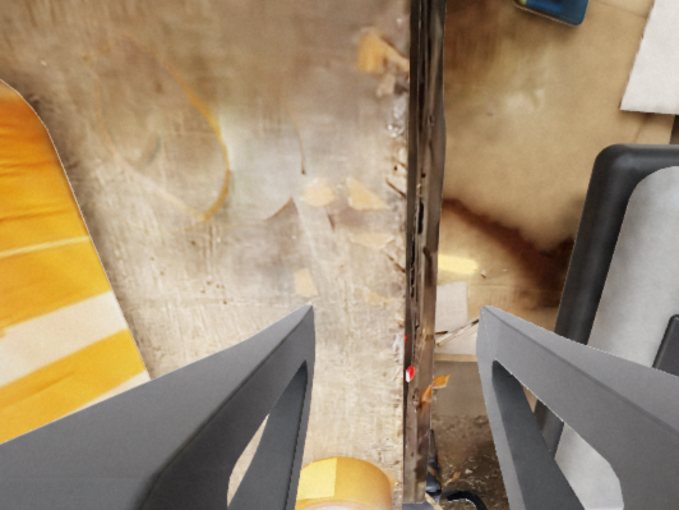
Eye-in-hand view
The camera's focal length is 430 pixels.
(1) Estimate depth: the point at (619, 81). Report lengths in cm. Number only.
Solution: 50.1
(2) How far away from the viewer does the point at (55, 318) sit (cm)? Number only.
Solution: 31.1
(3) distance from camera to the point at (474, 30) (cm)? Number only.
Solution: 48.9
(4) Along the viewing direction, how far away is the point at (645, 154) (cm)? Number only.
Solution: 44.0
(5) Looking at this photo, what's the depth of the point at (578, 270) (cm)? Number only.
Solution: 51.9
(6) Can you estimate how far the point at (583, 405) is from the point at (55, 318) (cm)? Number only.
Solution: 34.1
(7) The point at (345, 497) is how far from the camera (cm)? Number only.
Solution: 38.9
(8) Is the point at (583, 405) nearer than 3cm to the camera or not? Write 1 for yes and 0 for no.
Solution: 0
